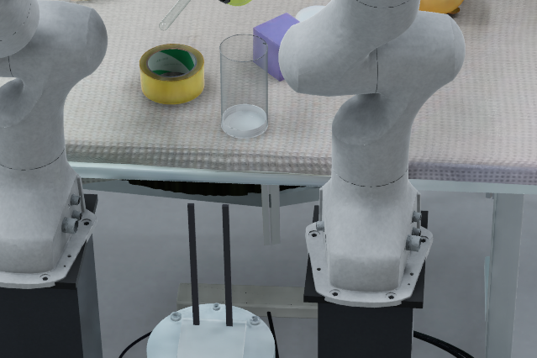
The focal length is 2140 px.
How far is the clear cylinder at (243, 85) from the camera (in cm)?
336.3
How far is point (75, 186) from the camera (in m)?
3.156
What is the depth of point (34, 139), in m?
3.052
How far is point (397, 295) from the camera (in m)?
3.049
